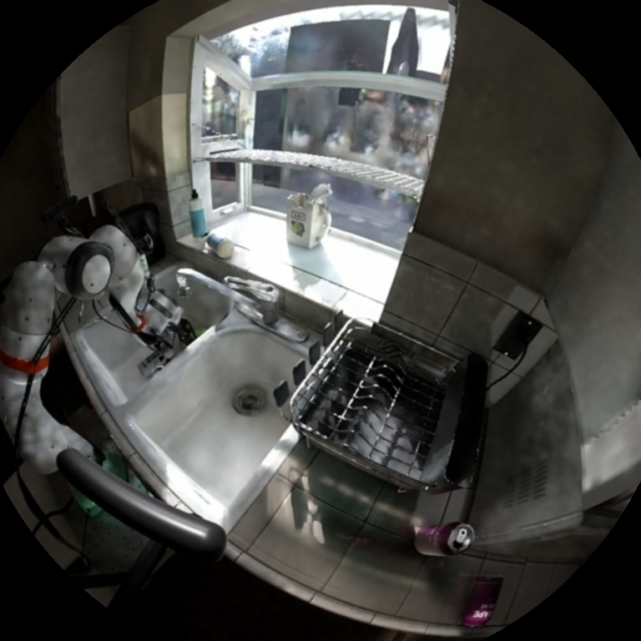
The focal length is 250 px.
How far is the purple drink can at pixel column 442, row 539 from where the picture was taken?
25.0 centimetres
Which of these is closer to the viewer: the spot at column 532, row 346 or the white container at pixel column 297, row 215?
the spot at column 532, row 346
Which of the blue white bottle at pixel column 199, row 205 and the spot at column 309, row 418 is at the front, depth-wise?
the spot at column 309, row 418
